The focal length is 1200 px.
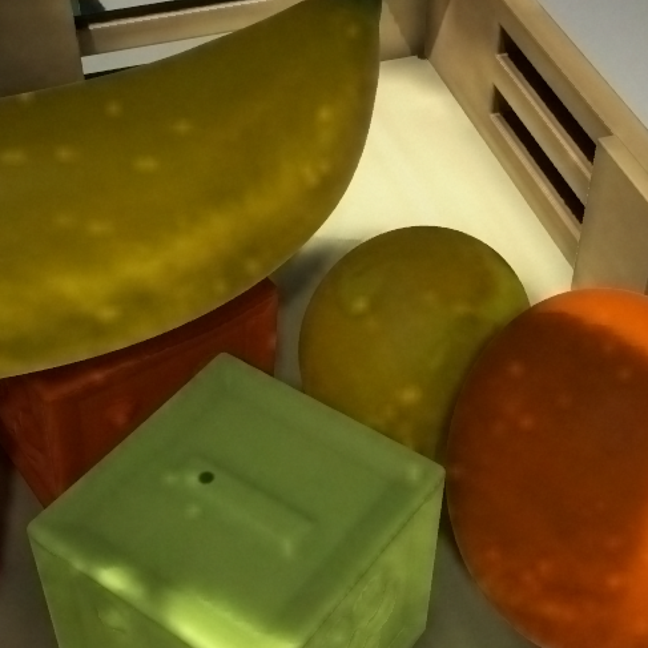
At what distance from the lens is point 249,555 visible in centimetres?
20.4

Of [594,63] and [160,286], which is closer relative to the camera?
[160,286]

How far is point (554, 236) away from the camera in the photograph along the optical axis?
0.339 meters

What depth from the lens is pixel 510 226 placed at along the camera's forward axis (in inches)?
13.59

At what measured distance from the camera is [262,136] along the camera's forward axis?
18.4cm

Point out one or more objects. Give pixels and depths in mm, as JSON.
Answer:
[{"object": "light green block", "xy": [298, 564], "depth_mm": 202}, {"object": "yellow banana", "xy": [168, 193], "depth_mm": 176}]

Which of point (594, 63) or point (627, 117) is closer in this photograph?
point (627, 117)

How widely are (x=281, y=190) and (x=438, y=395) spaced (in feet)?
0.265

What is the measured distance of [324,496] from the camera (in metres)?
0.213

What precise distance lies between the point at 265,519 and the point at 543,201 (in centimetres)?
16.7

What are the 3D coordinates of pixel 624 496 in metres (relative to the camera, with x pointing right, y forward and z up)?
(0.051, 0.201, -0.029)

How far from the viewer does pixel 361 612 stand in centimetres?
21.1

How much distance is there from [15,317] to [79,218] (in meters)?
0.017

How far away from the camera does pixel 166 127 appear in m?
0.179

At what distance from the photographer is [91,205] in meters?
0.172

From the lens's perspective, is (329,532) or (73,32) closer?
(329,532)

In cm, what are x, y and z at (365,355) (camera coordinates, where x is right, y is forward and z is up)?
(0.9, 25.2, -0.7)

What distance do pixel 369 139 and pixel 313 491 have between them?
7.32 inches
